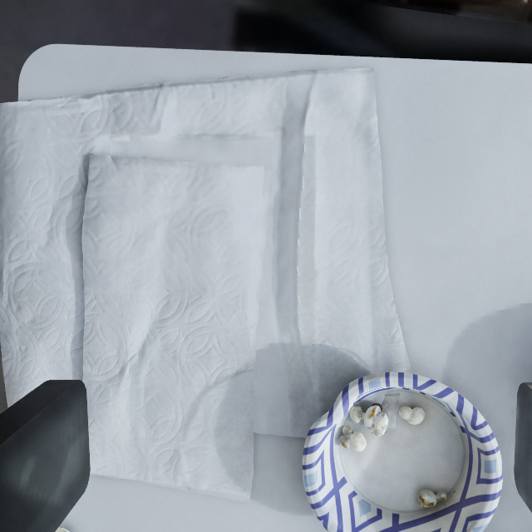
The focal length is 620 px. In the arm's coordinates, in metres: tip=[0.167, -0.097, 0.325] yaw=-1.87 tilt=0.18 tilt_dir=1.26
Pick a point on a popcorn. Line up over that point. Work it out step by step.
Popcorn: at (373, 412)
Spot straight below the gripper: (393, 257)
Gap right in the picture ≈ -0.013 m
Gap up in the picture ≈ -0.120 m
Picture right, in the arm's axes = (cos(yaw), sin(yaw)) = (cos(-1.87), sin(-1.87)) = (-0.295, -0.956)
Picture up, in the arm's axes = (-sin(yaw), cos(yaw)) = (0.956, -0.295)
Move = gap right · picture right + gap up · picture up = -0.013 · (-0.295, -0.956) + (-0.120) · (0.956, -0.295) = (-0.111, 0.048) m
Goal = tip + move = (0.167, -0.097) + (-0.111, 0.048) = (0.056, -0.049) m
Distance to move = √((-0.111)² + 0.048²) = 0.121 m
Lined up already (within 0.02 m)? 0.121 ≥ 0.02, so no
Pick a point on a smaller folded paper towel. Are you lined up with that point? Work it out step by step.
Smaller folded paper towel: at (158, 353)
Spot straight below the gripper: (393, 257)
Gap right in the picture ≈ -0.198 m
Gap up in the picture ≈ -0.084 m
Picture right, in the arm's axes = (cos(yaw), sin(yaw)) = (cos(-1.87), sin(-1.87)) = (-0.295, -0.956)
Picture up, in the arm's axes = (-sin(yaw), cos(yaw)) = (0.956, -0.295)
Move = gap right · picture right + gap up · picture up = -0.198 · (-0.295, -0.956) + (-0.084) · (0.956, -0.295) = (-0.022, 0.214) m
Goal = tip + move = (0.167, -0.097) + (-0.022, 0.214) = (0.145, 0.117) m
Distance to move = √((-0.022)² + 0.214²) = 0.215 m
Lined up (within 0.02 m)? 0.215 ≥ 0.02, so no
